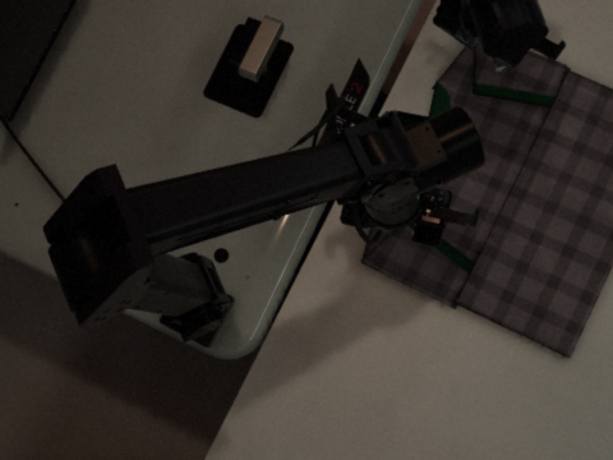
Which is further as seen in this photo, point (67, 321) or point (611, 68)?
point (67, 321)

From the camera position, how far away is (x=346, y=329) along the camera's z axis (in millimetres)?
1001

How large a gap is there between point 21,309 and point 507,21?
1.398m

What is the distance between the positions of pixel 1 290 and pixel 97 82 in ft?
2.980

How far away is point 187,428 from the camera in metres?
1.737

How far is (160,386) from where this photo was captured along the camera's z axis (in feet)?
5.781

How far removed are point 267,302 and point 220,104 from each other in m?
0.266

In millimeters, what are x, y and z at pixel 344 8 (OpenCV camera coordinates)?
(49, -289, 1086)

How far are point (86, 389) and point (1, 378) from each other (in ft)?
0.638

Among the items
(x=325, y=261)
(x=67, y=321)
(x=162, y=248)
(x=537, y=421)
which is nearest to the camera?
(x=162, y=248)

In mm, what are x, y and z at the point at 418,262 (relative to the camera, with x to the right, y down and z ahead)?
(134, 39, 999)

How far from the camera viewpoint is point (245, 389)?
0.999 metres

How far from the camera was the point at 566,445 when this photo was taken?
0.947m

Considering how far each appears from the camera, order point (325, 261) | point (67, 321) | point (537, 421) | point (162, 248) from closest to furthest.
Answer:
point (162, 248)
point (537, 421)
point (325, 261)
point (67, 321)

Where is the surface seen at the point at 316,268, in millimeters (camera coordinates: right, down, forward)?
(12, 48, 1021)

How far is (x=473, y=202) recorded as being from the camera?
1012mm

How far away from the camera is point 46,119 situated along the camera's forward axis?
110.1 cm

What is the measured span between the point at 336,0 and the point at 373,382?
49.3cm

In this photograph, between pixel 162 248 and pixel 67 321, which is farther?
pixel 67 321

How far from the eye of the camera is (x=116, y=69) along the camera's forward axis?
110.4cm

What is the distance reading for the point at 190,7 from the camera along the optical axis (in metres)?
1.111

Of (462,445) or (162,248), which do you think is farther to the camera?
(462,445)

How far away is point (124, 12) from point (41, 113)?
0.579 feet
